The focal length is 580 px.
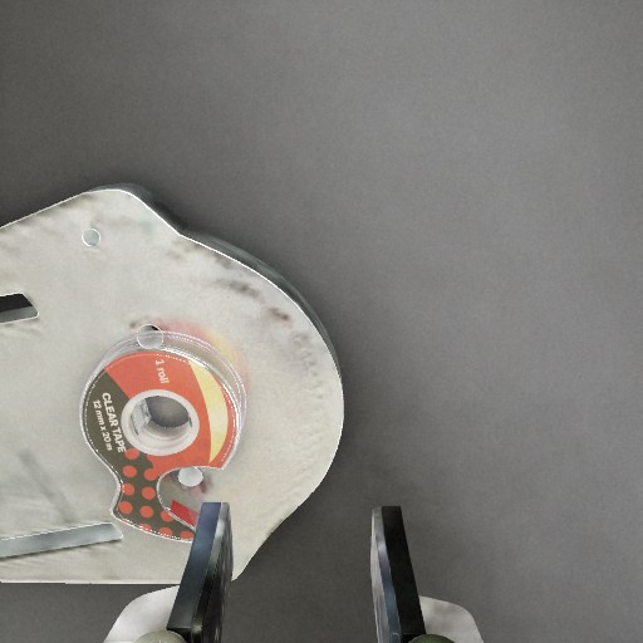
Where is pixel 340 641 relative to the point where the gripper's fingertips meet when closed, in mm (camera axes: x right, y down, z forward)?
(15, 122, 173)

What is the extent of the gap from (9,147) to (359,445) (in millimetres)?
196

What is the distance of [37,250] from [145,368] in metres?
0.062

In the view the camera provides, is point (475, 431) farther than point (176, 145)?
Yes

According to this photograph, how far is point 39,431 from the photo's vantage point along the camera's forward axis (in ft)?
0.824

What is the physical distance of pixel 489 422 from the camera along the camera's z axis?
0.276 meters

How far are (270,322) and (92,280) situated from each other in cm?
7.1

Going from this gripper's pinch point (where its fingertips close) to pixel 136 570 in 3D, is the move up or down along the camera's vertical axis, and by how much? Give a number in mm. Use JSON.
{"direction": "down", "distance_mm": 64}

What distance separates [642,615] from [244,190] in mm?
311

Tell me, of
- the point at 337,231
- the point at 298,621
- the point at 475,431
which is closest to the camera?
the point at 337,231

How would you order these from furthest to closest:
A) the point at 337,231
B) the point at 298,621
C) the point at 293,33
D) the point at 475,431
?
1. the point at 298,621
2. the point at 475,431
3. the point at 337,231
4. the point at 293,33

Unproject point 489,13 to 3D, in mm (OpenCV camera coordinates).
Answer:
(62, -113, 214)

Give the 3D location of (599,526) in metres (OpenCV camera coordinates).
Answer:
(0.143, 0.105, 0.299)

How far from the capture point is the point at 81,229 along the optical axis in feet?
0.724

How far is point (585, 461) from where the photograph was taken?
0.285 m

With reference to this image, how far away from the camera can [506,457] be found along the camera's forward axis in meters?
0.283

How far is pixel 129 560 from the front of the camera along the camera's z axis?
0.277 meters

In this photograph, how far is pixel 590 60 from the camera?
0.221 metres

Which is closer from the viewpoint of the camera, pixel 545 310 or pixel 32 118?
pixel 32 118

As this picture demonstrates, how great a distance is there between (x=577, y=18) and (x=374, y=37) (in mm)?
75

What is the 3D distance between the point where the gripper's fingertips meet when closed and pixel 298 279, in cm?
12.3

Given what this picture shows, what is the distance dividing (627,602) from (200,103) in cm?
33.2

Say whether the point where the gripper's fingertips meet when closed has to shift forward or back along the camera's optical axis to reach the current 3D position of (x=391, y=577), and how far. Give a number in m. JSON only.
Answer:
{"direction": "back", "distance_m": 0.025}

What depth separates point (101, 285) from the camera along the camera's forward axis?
0.229 m

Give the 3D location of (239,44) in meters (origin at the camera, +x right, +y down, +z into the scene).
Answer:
(-0.031, -0.103, 0.216)

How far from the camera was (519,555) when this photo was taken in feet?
0.999
